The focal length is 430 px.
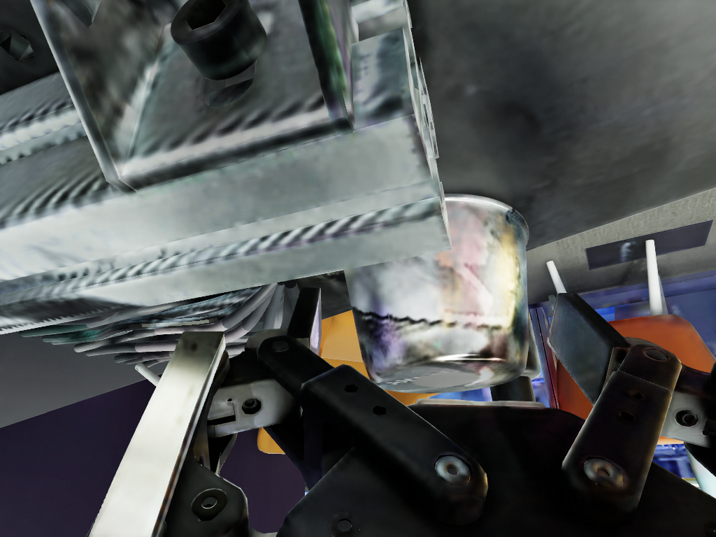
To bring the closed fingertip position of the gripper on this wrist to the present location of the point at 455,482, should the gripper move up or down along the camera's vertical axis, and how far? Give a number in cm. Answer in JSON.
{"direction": "down", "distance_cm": 2.3}

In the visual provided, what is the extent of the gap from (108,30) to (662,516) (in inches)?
4.66

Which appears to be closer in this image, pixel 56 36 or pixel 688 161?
pixel 56 36

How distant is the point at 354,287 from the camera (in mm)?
166

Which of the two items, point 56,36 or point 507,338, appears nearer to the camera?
point 56,36

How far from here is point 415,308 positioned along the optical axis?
0.142m

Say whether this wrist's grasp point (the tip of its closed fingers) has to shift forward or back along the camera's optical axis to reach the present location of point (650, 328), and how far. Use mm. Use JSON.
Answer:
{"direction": "forward", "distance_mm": 1431}

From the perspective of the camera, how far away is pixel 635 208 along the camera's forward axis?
16.4 cm

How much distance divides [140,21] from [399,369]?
116 mm

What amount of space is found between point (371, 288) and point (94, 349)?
8.39 inches

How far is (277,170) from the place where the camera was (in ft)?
0.199

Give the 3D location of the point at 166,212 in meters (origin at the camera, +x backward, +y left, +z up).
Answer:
(-0.069, 0.031, 0.009)

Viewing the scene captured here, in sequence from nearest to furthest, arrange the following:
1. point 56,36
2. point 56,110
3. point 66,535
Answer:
point 56,36 < point 56,110 < point 66,535

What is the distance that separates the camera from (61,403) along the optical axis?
47.8 cm

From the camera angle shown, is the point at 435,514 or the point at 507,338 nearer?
the point at 435,514

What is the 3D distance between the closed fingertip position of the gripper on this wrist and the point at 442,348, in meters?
0.039

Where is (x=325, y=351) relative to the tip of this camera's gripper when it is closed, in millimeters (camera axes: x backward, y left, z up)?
(-1316, 142, -274)

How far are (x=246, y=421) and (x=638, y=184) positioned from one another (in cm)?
15.0

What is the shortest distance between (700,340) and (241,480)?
167.5cm

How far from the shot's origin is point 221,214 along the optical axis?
7.0 centimetres

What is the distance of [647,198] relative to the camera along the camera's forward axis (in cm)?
15.8

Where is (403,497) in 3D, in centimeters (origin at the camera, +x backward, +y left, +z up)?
(-7.6, -0.8, -4.0)

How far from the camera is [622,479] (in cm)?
7.3

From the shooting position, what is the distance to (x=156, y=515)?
0.213 feet

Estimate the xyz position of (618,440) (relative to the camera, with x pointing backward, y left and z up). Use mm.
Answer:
(-81, -49, -32)

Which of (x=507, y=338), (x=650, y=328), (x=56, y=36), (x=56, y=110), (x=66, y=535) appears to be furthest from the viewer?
(x=650, y=328)

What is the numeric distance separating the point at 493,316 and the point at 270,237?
3.45 inches
